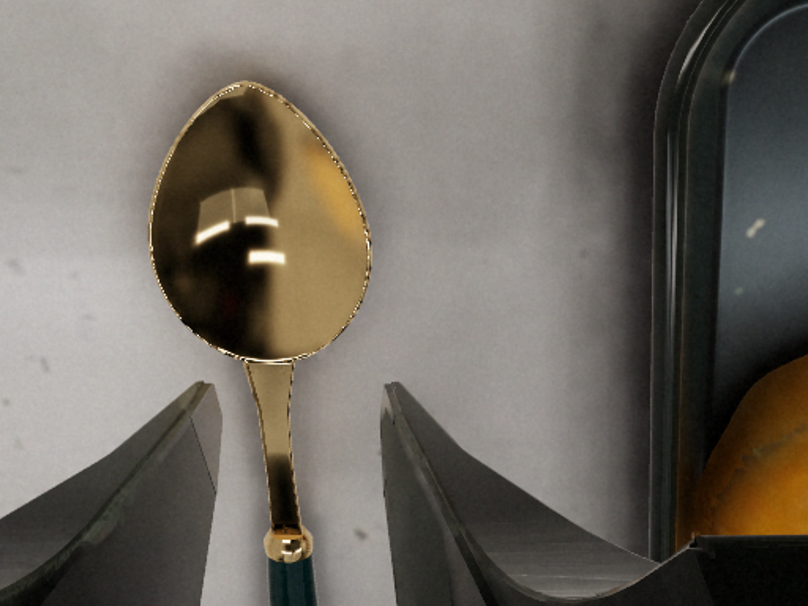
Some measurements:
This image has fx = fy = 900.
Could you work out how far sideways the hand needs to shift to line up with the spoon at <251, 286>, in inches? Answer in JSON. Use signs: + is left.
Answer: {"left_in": 0.4}
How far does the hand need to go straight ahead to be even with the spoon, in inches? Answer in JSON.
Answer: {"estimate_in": 1.3}
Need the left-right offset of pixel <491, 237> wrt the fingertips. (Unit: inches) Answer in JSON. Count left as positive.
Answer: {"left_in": -1.5}
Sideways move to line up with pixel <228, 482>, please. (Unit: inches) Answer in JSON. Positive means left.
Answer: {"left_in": 0.8}
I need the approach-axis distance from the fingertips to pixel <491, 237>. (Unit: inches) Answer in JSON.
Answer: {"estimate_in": 1.6}
